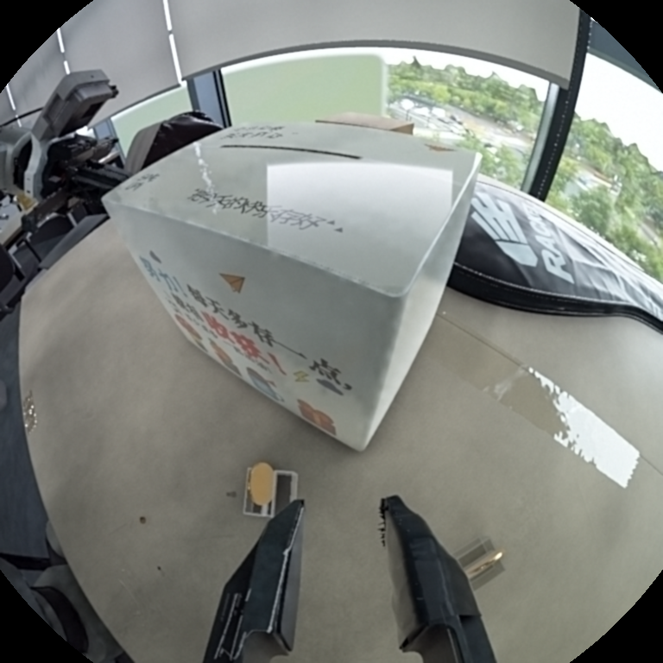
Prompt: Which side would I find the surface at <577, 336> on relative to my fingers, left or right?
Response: Right, judging by the image.

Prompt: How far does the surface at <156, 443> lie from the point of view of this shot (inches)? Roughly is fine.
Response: 7 in.

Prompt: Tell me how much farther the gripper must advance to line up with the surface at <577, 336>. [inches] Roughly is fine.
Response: 5 in more.

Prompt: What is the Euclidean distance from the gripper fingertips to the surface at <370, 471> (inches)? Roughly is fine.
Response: About 3 in.

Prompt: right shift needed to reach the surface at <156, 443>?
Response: nope

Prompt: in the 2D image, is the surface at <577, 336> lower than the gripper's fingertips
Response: Nope.

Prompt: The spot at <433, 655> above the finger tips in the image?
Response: Nope.

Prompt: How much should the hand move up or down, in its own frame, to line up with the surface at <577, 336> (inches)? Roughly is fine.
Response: 1 in up in the wrist view.

